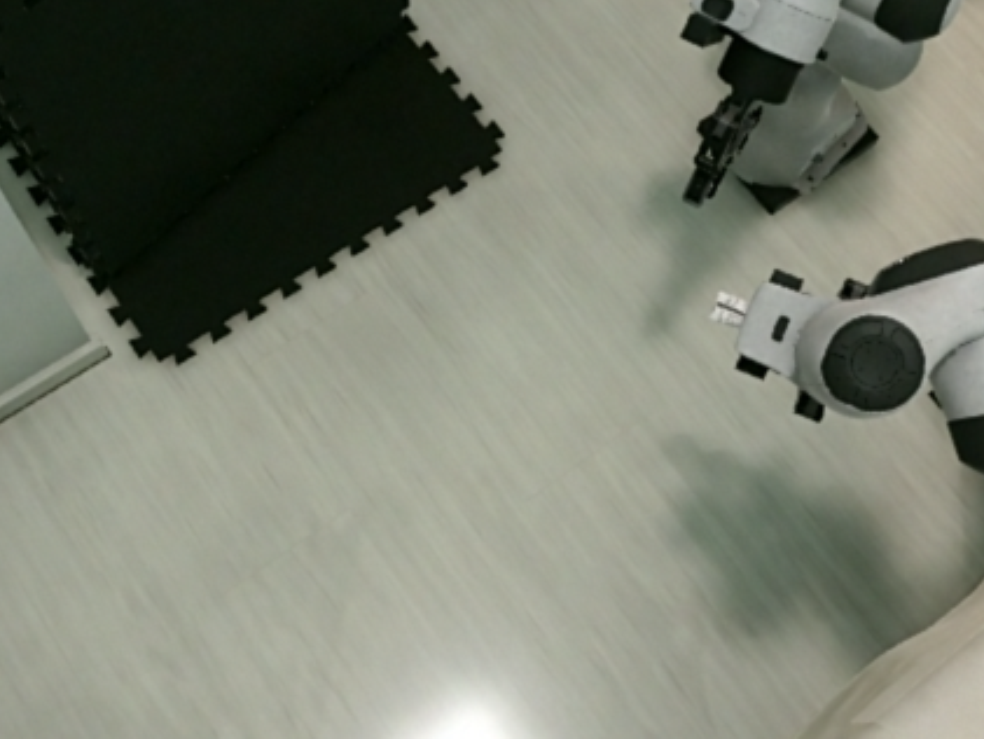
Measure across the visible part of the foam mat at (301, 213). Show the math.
True size ≈ 59.7 cm
Edge pixels: (135, 350), (460, 84)
Size in the image = sqrt((460 - 135)^2 + (350 - 84)^2) = 420 px
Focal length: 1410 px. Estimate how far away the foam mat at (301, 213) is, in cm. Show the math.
Depth = focal length * true size / size in the image = 1410 * 59.7 / 420 = 200.4 cm
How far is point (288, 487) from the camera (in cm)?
181.0
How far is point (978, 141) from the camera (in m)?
2.08
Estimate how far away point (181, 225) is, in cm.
194.2
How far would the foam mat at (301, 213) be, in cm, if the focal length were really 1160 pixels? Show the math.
Depth = focal length * true size / size in the image = 1160 * 59.7 / 420 = 164.9 cm
